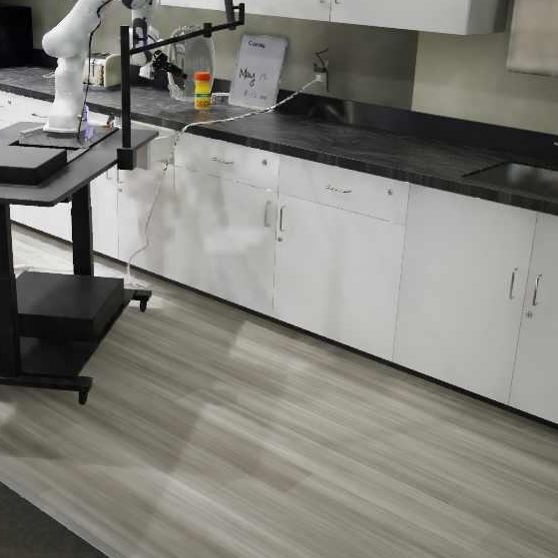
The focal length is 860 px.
Looking at pixel x=38, y=415 and the small whiteboard at pixel x=267, y=56, the one further back is the small whiteboard at pixel x=267, y=56.
From the yellow bottle at pixel x=204, y=97 to pixel x=112, y=14 it is 3.7 feet.
The direct distance between the door at pixel x=234, y=227 and the small whiteboard at pixel x=267, y=56 works out to 3.1 feet.
The door at pixel x=234, y=227 sits 12.1 feet from the camera.
Checking pixel x=112, y=14 against pixel x=200, y=334, the one with less depth is pixel x=200, y=334.
Of pixel x=252, y=341 and pixel x=167, y=401, the more distant from the viewpoint is pixel x=252, y=341.
